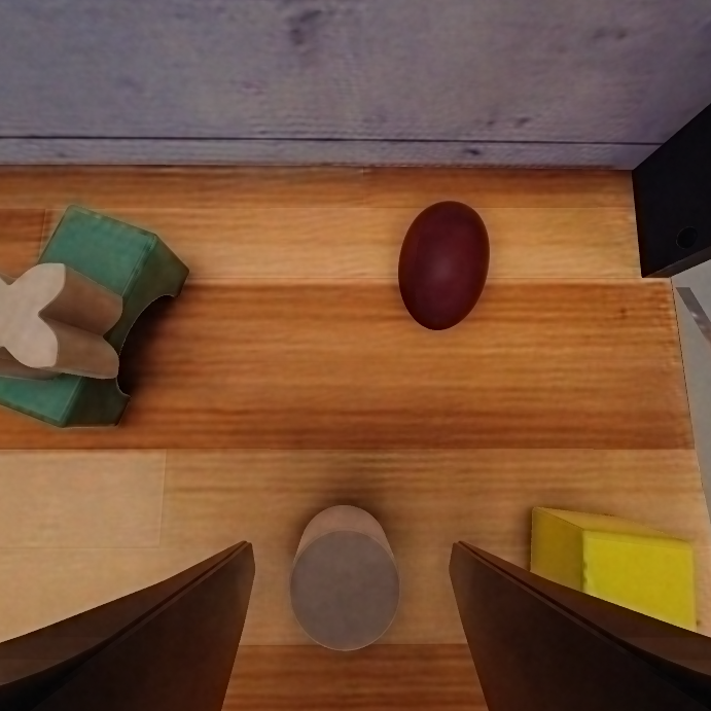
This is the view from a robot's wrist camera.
**Question:** The dark red egg at (440,238) and the cylinder at (354,597): which of them is farther from the lens?
**Answer:** dark red egg

**Question:** The surface at (617,347) and the surface at (187,587): which of them is farther from the lens?
**Answer:** surface at (617,347)

**Question:** The surface at (287,669) and the surface at (652,363): which of them is farther from the lens?
**Answer:** surface at (652,363)

